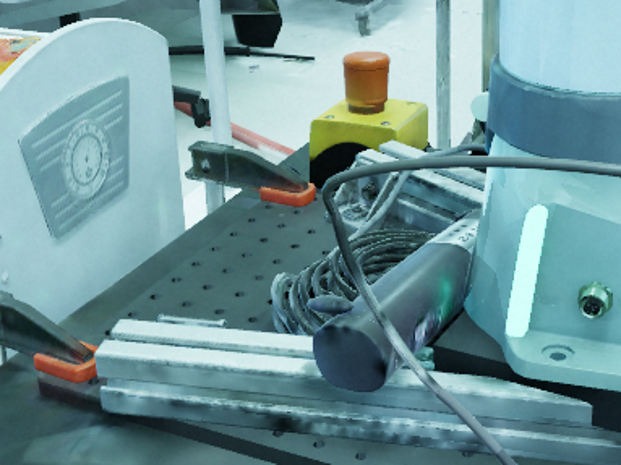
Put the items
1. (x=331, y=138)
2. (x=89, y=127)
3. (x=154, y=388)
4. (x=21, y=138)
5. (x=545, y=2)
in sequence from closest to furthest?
(x=545, y=2), (x=154, y=388), (x=21, y=138), (x=89, y=127), (x=331, y=138)

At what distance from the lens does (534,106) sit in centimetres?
61.6

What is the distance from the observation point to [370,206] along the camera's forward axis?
92.9cm

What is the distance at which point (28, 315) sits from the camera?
75.6cm

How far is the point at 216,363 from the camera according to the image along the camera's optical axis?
0.682 meters

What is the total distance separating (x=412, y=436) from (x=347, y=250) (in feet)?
0.575

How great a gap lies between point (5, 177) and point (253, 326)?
199 millimetres

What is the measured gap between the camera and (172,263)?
90.0 cm

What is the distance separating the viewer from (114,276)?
3.213 feet

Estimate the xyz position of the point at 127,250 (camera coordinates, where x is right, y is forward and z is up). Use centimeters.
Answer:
(-14.5, 99.1, -1.4)

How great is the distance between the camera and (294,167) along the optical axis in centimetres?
104.5

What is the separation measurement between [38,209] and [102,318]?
0.327ft

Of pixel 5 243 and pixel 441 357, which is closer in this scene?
pixel 441 357

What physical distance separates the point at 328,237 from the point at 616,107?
338 millimetres

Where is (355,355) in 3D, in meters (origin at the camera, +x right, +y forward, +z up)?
(0.023, 0.638, -0.063)

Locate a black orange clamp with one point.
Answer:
(234, 162)

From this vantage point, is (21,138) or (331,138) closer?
(21,138)

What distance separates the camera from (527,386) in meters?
0.648
